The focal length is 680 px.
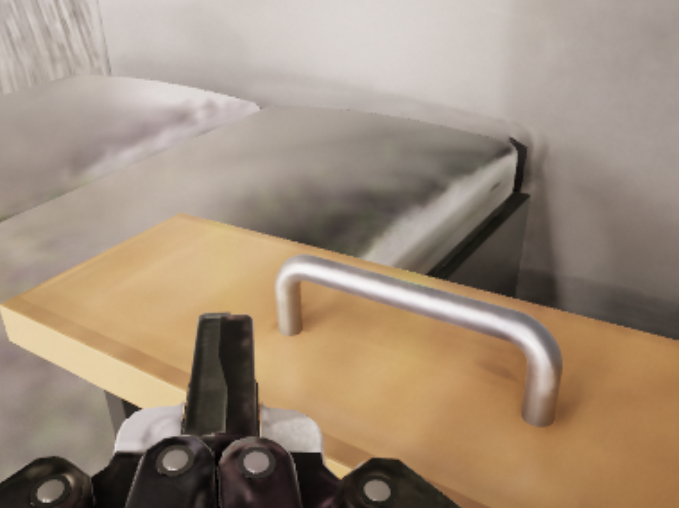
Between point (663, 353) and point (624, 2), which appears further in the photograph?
point (624, 2)

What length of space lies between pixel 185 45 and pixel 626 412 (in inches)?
46.89

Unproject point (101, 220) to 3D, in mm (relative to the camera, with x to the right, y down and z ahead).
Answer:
(-249, -35, 689)

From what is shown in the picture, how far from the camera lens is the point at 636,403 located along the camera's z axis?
0.727 feet

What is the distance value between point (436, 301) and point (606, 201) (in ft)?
2.711

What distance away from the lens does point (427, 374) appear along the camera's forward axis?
236 millimetres

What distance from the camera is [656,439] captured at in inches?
8.16

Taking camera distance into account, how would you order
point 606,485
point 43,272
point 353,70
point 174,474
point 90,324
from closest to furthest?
1. point 174,474
2. point 606,485
3. point 90,324
4. point 43,272
5. point 353,70

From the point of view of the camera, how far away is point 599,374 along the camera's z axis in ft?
0.770

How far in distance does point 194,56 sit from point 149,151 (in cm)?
40.9

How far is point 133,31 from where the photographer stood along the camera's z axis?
131.8 centimetres

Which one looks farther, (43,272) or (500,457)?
(43,272)

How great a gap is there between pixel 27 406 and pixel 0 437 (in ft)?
0.097

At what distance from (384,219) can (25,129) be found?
0.591 m

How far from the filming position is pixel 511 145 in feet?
2.968

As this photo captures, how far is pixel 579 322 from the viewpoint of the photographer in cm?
26.3

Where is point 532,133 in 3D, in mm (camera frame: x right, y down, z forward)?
(262, -165, 986)

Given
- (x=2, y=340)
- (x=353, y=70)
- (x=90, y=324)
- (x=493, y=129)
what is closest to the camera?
(x=90, y=324)

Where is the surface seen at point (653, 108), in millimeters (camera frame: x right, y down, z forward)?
(380, -177, 896)

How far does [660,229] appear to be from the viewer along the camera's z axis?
0.948m

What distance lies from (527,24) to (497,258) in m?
0.307

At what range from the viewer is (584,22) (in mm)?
897
